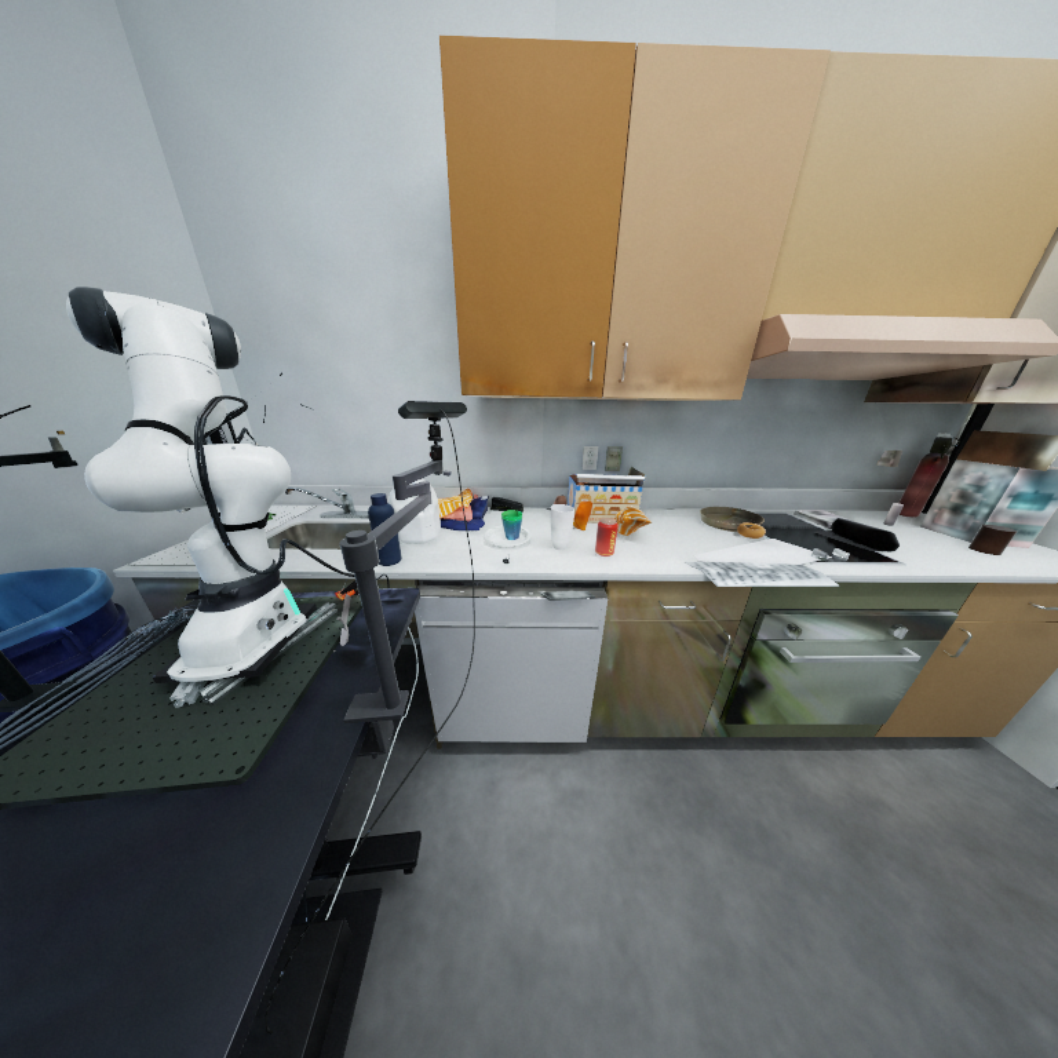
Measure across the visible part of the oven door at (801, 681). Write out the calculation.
Actual size ≈ 64.9 cm
Edge pixels: (735, 680), (911, 684)
Apparent size = √((911 - 735)² + (684 - 680)²) = 176 px
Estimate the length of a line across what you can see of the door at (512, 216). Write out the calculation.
Actual size ≈ 45.6 cm
Edge pixels: (450, 214), (618, 221)
Apparent size = √((618 - 450)² + (221 - 214)²) = 168 px
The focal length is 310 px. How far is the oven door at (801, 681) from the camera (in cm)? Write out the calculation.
Depth = focal length · actual size / apparent size = 310 · 64.9 / 176 = 114.3 cm
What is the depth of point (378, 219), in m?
1.096
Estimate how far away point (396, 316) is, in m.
1.207
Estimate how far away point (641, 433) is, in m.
1.386
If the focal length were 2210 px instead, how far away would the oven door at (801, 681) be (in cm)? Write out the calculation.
Depth = focal length · actual size / apparent size = 2210 · 64.9 / 176 = 814.9 cm
